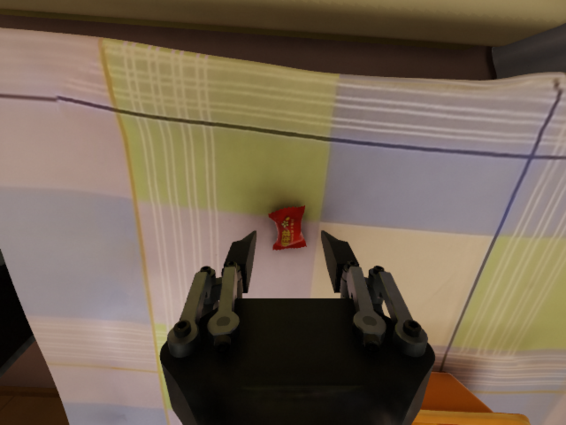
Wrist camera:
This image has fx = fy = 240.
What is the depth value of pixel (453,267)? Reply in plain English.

Relative to the camera, pixel (453,267) sits at a depth of 0.236 m.

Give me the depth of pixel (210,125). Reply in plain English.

Pixel (210,125) has a depth from the camera of 0.186 m.

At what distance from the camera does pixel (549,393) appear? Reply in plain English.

From where the picture was taken, pixel (549,393) is about 0.300 m away.

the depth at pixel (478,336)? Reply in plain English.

Measured from the camera, pixel (478,336) is 0.264 m away.

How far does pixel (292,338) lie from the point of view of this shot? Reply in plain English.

In camera coordinates, pixel (292,338) has a depth of 0.085 m.

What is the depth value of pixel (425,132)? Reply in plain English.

Seen from the camera, pixel (425,132) lies at a depth of 0.189 m.

